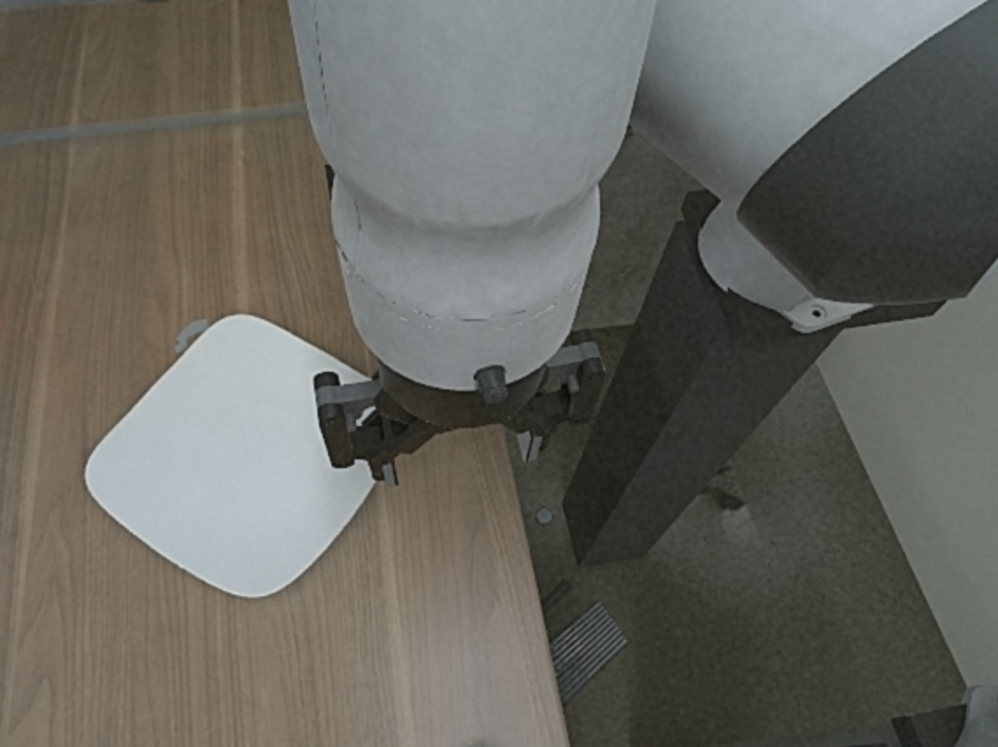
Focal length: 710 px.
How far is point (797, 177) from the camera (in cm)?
17.4
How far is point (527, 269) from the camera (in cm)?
20.7
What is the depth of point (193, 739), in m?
0.504
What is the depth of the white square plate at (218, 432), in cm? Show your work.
Physical size ≈ 21.0 cm
Edges: (165, 556), (326, 354)
Size in pixels = √((326 - 165)² + (556 - 354)²) = 258 px
Depth = focal length · physical size / size in pixels = 710 · 21.0 / 258 = 57.8 cm
